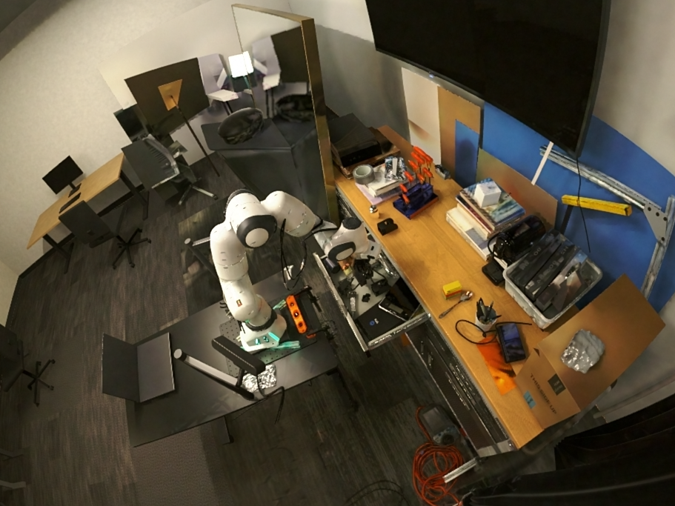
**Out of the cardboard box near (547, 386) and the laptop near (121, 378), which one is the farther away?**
That would be the laptop.

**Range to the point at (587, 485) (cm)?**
Estimated at 54.8 cm.

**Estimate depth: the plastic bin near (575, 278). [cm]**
Estimated at 91.9 cm.

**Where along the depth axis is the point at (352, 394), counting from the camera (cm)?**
It's 197.9 cm away.

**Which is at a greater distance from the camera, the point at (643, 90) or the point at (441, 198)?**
Probably the point at (441, 198).

